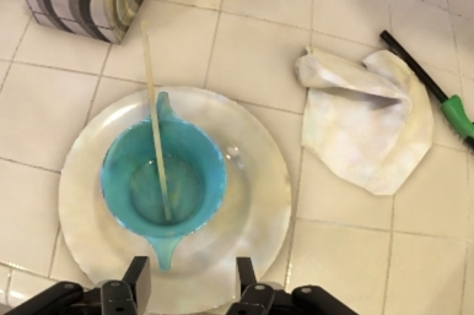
Query: How far does the hand have to reach forward to get level with the stirrer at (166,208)?
A. 2.4 in B. 3.5 in C. 5.2 in
Result: C
Query: To get the tool pointing straight at the crumpled napkin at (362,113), which way do I go and by how much?
A. left 6.8 in, up 3.5 in B. left 6.8 in, down 3.5 in C. right 6.8 in, down 3.5 in D. right 6.8 in, up 3.5 in
Result: D
Query: L/R offset to the stirrer from the tips?
A. right 1.2 in B. left 1.2 in
Result: B
